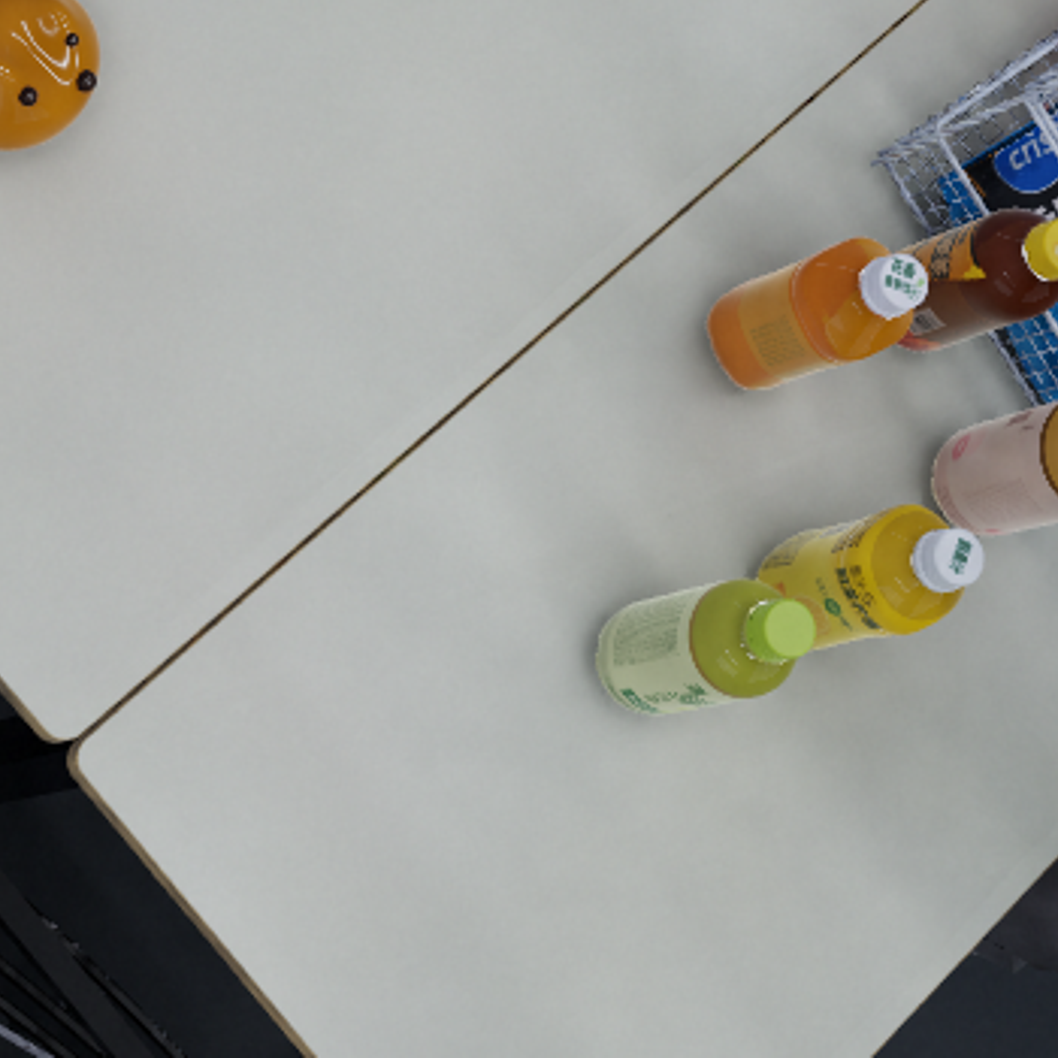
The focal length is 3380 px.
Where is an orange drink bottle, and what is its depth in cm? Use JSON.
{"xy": [760, 352], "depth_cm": 176.4}
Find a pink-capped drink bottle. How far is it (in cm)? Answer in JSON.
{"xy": [1038, 451], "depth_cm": 174.6}
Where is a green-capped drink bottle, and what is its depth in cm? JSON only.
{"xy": [657, 645], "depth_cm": 167.8}
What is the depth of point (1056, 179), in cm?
183.5
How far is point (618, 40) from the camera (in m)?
1.823
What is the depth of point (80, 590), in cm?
164.4
